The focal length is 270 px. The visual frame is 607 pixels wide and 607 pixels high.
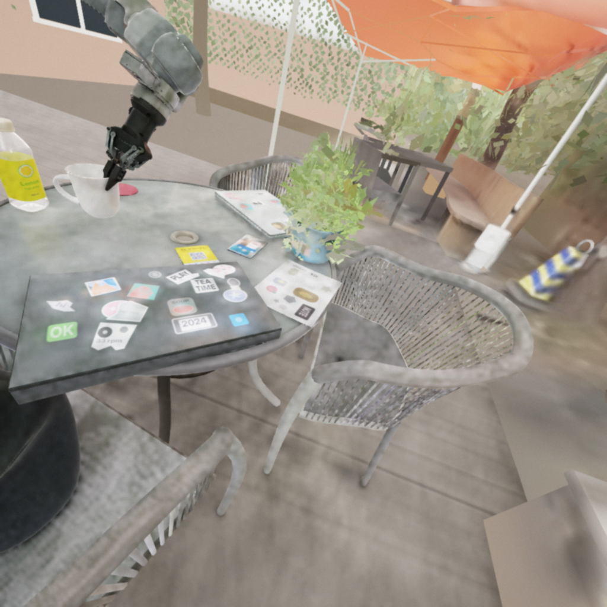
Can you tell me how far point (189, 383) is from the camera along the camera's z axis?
1.206m

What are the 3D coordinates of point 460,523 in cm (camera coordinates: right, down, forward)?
(59.9, 83.8, 104.3)

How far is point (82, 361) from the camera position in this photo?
362 millimetres

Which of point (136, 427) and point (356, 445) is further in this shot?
point (356, 445)

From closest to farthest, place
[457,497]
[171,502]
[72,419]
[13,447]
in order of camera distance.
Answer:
1. [171,502]
2. [13,447]
3. [72,419]
4. [457,497]

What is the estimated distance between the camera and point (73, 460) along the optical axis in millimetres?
511

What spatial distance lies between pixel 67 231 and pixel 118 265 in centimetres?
17.3

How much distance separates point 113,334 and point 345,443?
1049 mm

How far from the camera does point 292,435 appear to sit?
3.741ft

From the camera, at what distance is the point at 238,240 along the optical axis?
2.520ft

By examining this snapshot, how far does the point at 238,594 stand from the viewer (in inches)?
30.13

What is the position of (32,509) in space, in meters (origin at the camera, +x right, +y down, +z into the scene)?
(-0.442, 0.336, 0.447)

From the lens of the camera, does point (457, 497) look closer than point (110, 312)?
No

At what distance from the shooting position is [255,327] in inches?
19.35

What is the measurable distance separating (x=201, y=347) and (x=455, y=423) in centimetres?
144.3

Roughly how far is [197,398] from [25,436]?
0.810 meters

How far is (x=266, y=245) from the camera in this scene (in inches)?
31.27

